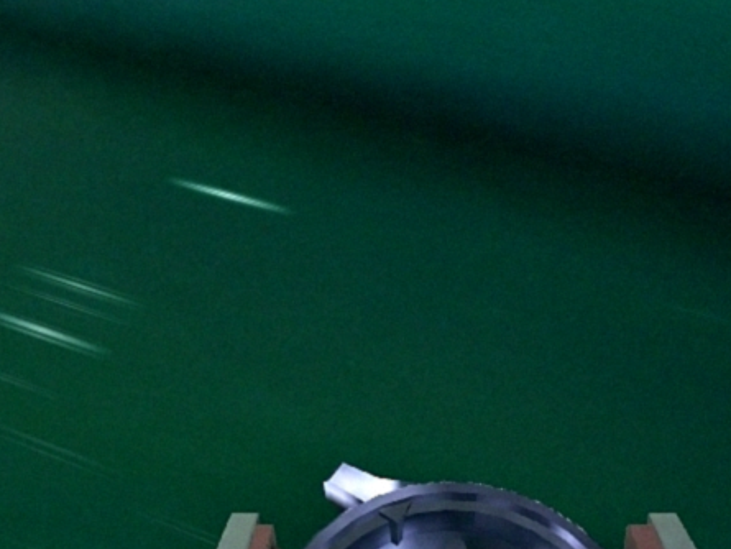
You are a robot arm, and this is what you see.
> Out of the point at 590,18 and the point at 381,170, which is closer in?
the point at 381,170
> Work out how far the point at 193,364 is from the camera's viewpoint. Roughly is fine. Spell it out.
nineteen centimetres
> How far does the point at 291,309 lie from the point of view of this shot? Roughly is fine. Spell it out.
twenty centimetres
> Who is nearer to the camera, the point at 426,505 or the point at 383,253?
the point at 426,505
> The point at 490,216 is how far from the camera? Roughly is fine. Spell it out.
twenty-one centimetres
